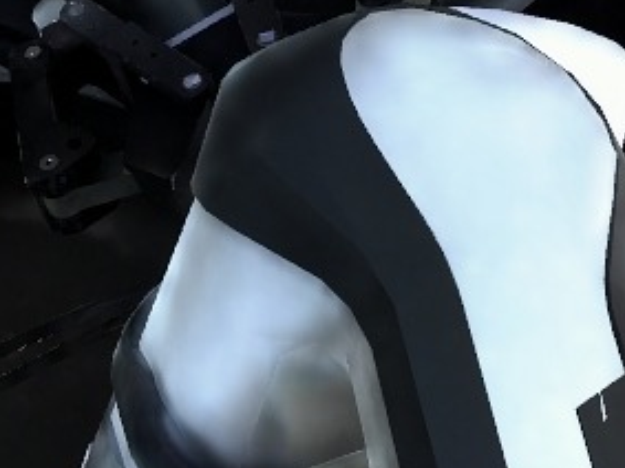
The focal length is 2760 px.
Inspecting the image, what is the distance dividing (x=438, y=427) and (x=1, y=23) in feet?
1.883

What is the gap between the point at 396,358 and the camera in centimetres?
53.3

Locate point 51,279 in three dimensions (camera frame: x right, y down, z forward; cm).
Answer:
(-9.8, 1.7, 103.5)

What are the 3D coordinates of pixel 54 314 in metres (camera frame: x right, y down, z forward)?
(-0.097, 0.030, 1.033)

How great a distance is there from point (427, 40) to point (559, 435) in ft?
0.352

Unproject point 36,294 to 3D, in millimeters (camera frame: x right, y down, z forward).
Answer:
(-103, 23, 1034)

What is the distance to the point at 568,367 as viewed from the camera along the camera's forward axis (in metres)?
0.536

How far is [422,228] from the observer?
553 mm

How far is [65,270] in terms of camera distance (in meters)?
1.036

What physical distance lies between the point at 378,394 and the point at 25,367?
0.323m

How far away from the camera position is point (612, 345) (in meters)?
0.550

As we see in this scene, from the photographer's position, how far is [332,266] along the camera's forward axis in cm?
55.8

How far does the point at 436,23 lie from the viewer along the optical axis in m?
0.599

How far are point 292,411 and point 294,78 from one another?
0.070 m

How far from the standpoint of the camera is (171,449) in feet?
1.959

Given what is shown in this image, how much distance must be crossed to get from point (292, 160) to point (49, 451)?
1.567 feet

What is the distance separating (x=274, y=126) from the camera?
575 millimetres
